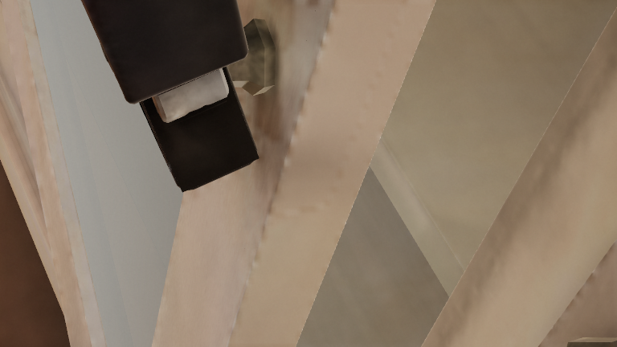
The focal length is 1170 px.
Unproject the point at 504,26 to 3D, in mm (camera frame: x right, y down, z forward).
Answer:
(87, -65, 521)

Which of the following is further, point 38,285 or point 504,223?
point 38,285

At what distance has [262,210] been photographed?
0.313m

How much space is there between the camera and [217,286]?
36.7 cm

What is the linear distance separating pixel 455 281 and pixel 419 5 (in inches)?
8.00

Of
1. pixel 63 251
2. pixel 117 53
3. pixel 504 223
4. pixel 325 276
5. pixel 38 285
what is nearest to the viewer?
pixel 117 53

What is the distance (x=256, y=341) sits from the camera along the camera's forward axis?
36.7 cm

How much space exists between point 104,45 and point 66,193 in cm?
49.2

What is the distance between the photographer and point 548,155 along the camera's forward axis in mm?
327

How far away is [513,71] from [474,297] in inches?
6.09

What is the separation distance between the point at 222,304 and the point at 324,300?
0.402m

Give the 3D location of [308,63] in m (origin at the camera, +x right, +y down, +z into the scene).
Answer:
(0.000, -0.025, 0.267)

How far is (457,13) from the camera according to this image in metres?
0.520

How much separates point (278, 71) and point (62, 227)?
17.17 inches

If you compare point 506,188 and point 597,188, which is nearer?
point 597,188

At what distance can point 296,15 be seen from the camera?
27.1 centimetres

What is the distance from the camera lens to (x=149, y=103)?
0.268 m

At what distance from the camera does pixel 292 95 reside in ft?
0.920

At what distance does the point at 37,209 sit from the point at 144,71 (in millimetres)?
658

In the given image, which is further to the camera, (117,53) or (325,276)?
(325,276)

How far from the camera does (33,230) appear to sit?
0.879 m

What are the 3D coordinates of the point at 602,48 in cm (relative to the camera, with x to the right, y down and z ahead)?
(7.4, -3.2, 29.7)

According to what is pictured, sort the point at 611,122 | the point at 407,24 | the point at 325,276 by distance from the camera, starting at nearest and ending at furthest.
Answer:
the point at 407,24, the point at 611,122, the point at 325,276
